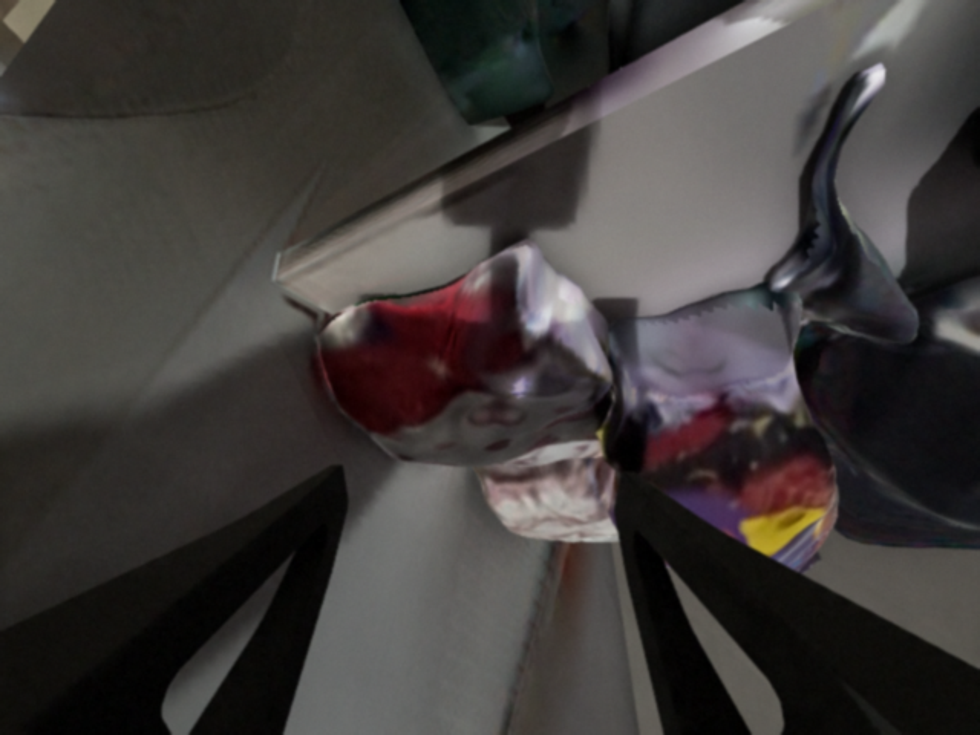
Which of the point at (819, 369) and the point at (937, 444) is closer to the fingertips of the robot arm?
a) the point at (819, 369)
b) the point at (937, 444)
a)
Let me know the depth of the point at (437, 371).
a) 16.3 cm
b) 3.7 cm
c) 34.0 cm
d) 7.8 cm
a)
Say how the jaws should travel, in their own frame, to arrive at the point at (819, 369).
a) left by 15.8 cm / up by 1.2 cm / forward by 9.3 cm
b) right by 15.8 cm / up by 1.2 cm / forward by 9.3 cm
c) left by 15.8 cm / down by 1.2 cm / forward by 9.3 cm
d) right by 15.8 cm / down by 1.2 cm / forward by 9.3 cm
d)
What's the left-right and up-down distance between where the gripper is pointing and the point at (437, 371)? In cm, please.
left by 1.8 cm / up by 0.5 cm
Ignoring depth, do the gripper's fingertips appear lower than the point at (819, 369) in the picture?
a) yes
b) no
a)
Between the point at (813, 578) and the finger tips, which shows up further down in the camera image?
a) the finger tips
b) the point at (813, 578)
b)
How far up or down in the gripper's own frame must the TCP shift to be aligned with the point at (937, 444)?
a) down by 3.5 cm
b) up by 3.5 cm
a)
